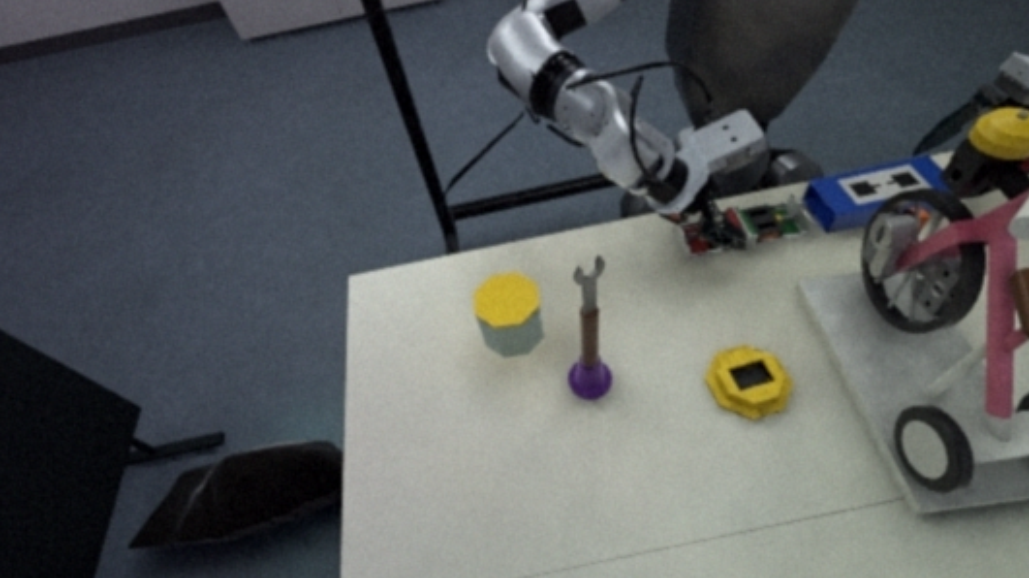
Q: Is the octagonal transparent container or the spanner the nearer one?
A: The spanner.
Q: i wonder if the octagonal transparent container is wider than 5 inches
Yes or no?
A: No.
Q: How far apart, point to point, are the spanner @ [592, 328] and the octagonal transparent container @ [514, 305]? I need it in inches. Roughly is fine. Don't use digits.
A: Four inches.
